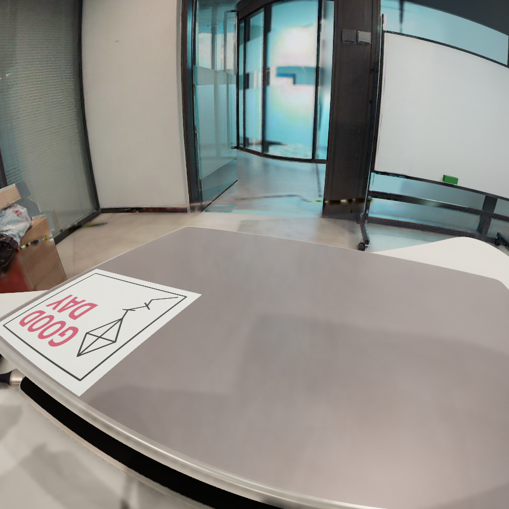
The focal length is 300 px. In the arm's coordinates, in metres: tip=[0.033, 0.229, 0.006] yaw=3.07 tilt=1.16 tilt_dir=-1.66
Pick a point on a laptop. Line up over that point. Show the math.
Laptop: at (318, 390)
Where the gripper would land: (289, 487)
Gap right in the picture ≈ 0.008 m
Gap up in the picture ≈ 0.025 m
Picture right, in the arm's axes = (cos(yaw), sin(yaw)) = (cos(3.07), sin(3.07)) = (-0.997, 0.072)
Picture up, in the arm's axes = (-sin(yaw), cos(yaw)) = (-0.072, -0.997)
Move = gap right × picture right + gap up × picture up = 0.008 × (-0.997, 0.072) + 0.025 × (-0.072, -0.997) = (-0.010, -0.024) m
Target = tip + move = (0.033, 0.229) + (-0.010, -0.024) = (0.023, 0.205) m
Distance to move = √((-0.010)² + (-0.024)²) = 0.026 m
Lined up before moving (within 0.02 m)? 0.026 ≥ 0.02, so no
